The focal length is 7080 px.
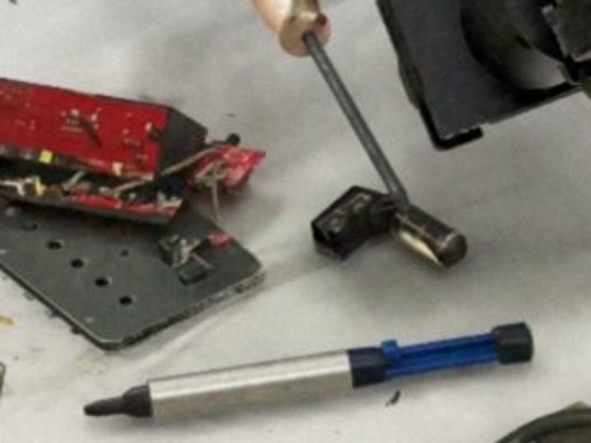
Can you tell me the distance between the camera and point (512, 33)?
2696 millimetres

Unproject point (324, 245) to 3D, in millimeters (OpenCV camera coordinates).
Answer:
(12, 10, 3005)

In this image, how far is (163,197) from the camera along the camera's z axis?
9.906 ft

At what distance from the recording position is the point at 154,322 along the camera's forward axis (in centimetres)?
297.4

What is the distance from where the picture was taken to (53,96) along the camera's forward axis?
3.031 metres

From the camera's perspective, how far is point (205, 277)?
299.6 centimetres

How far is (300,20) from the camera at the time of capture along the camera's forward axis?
9.601 ft

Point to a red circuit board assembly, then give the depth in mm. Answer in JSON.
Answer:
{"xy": [98, 149], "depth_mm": 3019}

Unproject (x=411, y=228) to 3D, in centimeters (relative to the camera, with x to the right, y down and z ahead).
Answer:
(4.9, 0.3, 299.8)

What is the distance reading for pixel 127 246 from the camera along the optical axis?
3.019 m

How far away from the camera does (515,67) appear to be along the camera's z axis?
8.958ft
